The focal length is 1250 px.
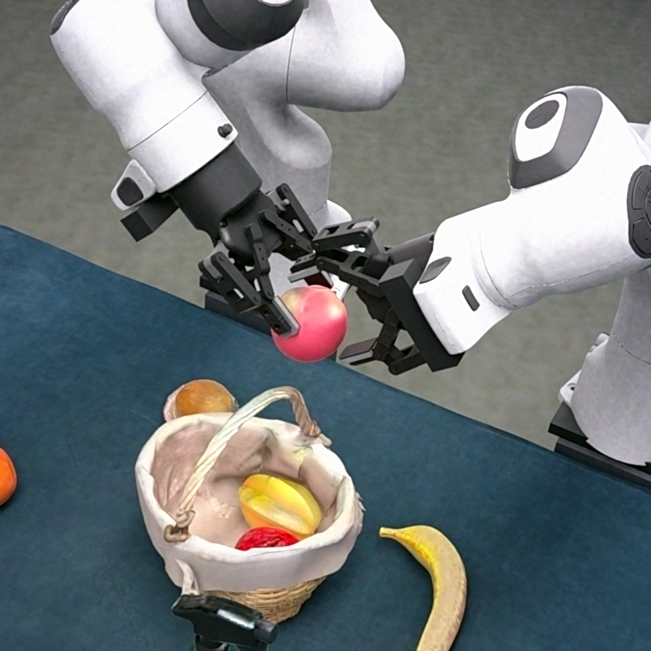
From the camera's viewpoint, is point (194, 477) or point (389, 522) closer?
point (194, 477)

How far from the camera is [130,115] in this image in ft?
3.456

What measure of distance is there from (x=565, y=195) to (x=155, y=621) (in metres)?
0.614

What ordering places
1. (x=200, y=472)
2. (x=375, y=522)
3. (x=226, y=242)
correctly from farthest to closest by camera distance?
1. (x=375, y=522)
2. (x=200, y=472)
3. (x=226, y=242)

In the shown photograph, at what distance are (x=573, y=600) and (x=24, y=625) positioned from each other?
56.6 cm

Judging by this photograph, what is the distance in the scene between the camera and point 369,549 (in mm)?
1347

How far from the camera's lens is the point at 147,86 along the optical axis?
1.044 meters

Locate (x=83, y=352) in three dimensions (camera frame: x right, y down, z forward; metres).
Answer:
(-0.301, 0.033, 1.549)

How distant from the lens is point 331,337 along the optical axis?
113.3 centimetres

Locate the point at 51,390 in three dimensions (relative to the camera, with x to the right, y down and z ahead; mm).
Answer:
(-327, 78, 1492)

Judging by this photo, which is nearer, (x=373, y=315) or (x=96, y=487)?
(x=373, y=315)

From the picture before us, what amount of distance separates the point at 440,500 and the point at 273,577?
0.973 ft

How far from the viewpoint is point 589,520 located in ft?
4.618

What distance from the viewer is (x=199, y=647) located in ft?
3.072

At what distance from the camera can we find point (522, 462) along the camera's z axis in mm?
1469

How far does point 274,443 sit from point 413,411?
26.4cm

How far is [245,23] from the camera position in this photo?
1017mm
